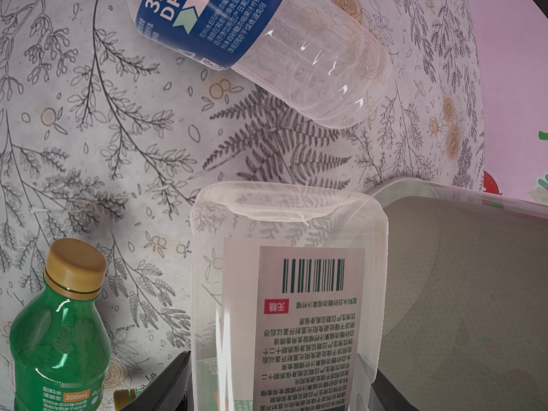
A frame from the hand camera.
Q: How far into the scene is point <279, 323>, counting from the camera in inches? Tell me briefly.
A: In this image, the depth of point <279, 323> is roughly 2.4 inches.
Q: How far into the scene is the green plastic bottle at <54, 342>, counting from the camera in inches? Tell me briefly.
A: In this image, the depth of the green plastic bottle at <54, 342> is roughly 3.6 inches.
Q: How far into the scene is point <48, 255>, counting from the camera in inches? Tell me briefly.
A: In this image, the depth of point <48, 255> is roughly 3.8 inches.
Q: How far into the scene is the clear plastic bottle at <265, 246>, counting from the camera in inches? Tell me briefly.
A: In this image, the depth of the clear plastic bottle at <265, 246> is roughly 2.4 inches.
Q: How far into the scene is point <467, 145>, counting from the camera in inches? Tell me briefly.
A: In this image, the depth of point <467, 145> is roughly 12.0 inches.
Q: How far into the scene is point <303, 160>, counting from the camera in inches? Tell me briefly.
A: In this image, the depth of point <303, 160> is roughly 7.5 inches.
